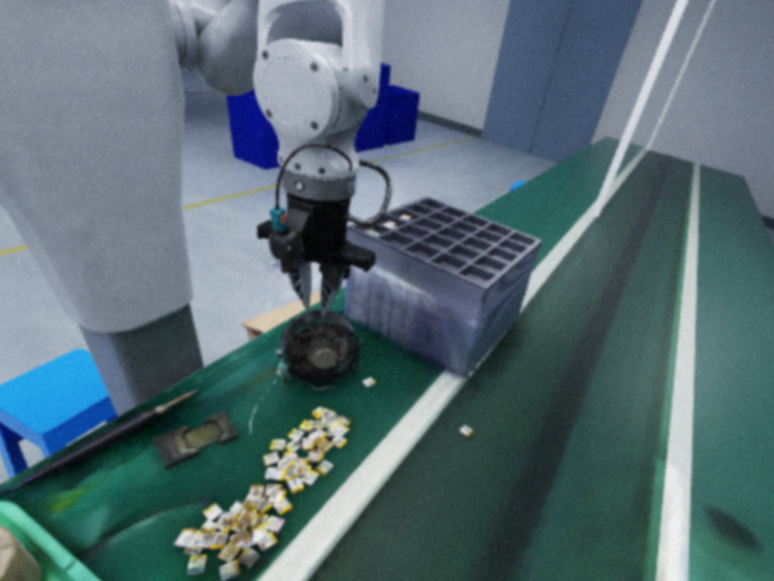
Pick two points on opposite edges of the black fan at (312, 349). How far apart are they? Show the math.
Physical size ≈ 13.4 cm
Endpoints: (275, 349), (358, 349)
Size in pixels = 358 - 275 = 83 px
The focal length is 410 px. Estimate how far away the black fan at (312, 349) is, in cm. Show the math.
Depth = focal length · physical size / size in pixels = 410 · 13.4 / 83 = 66.2 cm
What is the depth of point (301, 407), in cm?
67.0
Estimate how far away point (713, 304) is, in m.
1.295
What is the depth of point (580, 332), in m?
1.026
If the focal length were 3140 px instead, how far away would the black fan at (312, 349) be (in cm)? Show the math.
Depth = focal length · physical size / size in pixels = 3140 · 13.4 / 83 = 506.9 cm
